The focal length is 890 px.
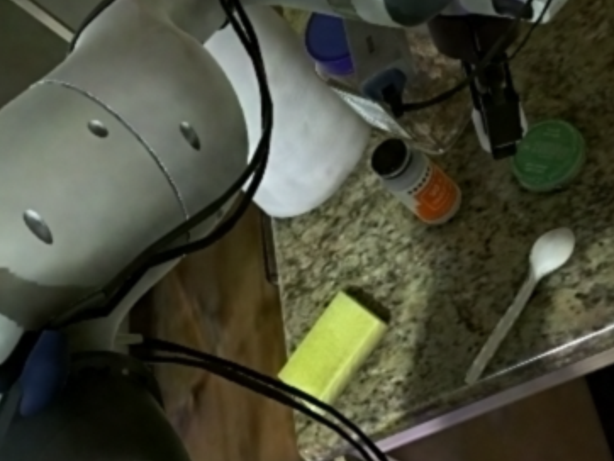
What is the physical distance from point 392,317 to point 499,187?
0.170 meters

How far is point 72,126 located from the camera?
1.245 ft

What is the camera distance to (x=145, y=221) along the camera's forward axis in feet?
1.272

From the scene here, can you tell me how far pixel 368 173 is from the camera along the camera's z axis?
101.9 centimetres

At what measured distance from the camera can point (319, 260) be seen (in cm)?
100.6

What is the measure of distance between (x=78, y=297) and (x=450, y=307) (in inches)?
21.70

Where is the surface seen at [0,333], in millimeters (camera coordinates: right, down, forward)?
(-124, 42, 356)

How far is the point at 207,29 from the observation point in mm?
566

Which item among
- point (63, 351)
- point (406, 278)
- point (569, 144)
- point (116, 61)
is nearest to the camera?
point (63, 351)

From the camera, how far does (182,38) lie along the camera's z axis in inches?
17.05

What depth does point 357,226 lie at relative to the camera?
99.4 cm

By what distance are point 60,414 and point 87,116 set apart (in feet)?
0.427

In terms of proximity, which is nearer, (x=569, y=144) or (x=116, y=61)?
(x=116, y=61)

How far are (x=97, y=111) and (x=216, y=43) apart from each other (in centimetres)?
50.2

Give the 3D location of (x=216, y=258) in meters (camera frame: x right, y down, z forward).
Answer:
(-0.274, 0.084, 2.663)

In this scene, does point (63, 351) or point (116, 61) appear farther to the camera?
point (116, 61)

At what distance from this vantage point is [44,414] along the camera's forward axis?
332mm
